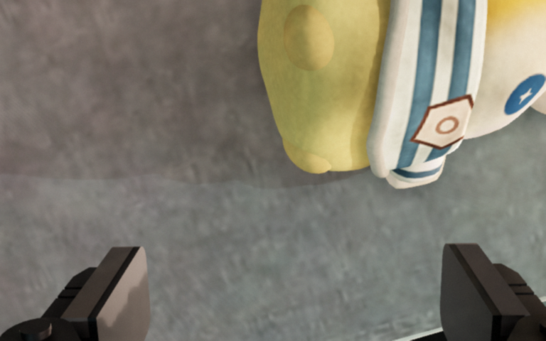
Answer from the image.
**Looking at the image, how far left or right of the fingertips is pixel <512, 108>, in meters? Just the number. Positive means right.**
+0.104

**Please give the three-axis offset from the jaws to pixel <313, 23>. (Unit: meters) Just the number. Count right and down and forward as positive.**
(+0.008, -0.054, +0.134)

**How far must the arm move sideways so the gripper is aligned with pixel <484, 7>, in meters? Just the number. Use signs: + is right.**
+0.083

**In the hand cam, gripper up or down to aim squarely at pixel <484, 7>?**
up

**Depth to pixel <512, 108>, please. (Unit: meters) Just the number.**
0.305

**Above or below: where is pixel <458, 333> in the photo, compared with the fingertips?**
below

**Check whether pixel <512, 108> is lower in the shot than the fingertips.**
no

